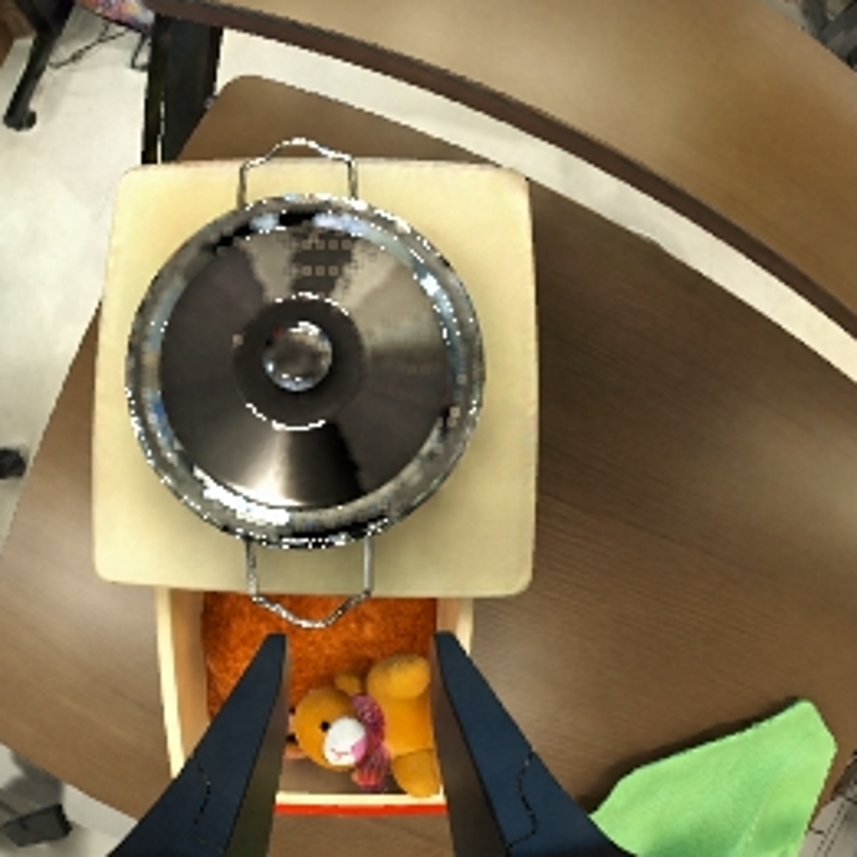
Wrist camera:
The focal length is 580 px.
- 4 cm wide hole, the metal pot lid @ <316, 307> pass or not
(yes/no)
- No.
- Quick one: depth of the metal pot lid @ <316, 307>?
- 155 mm.
